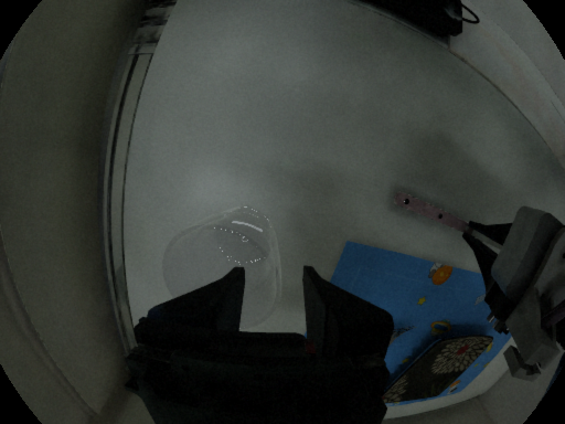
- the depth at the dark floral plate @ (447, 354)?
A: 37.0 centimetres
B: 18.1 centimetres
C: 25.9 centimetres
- C
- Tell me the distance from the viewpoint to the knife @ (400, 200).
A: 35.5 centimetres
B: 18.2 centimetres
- B
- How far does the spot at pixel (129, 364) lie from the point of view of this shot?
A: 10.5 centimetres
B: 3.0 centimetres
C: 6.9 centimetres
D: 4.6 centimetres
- D
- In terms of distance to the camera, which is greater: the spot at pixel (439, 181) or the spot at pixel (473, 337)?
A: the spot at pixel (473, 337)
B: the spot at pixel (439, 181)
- A
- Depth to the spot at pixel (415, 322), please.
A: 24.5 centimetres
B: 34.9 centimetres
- A
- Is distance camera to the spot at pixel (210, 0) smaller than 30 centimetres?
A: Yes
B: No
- A
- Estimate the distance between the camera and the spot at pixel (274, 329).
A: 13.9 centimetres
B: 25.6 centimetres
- B
